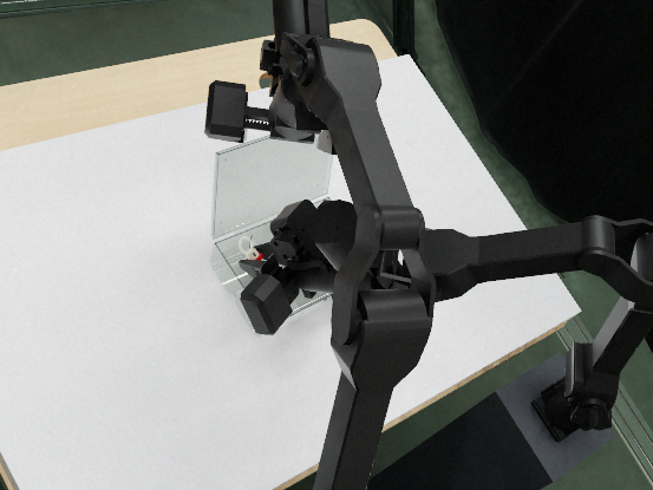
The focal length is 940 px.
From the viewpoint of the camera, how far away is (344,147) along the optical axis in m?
0.847

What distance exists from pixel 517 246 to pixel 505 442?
0.403m

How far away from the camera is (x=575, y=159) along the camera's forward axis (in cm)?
220.5

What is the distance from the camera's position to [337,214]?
0.983 m

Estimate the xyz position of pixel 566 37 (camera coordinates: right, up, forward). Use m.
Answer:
(0.539, 0.467, 2.049)

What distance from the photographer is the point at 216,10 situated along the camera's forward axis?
2.249m

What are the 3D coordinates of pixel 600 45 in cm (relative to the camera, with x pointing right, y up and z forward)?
(60.5, 44.1, 200.4)

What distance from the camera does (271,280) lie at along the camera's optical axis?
1.053 metres

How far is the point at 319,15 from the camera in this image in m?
0.943

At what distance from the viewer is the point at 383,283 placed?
0.993 metres

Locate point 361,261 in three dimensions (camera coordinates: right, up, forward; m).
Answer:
(0.031, -0.014, 0.793)

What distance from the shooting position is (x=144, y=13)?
2.163 meters

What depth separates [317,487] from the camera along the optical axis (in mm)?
898
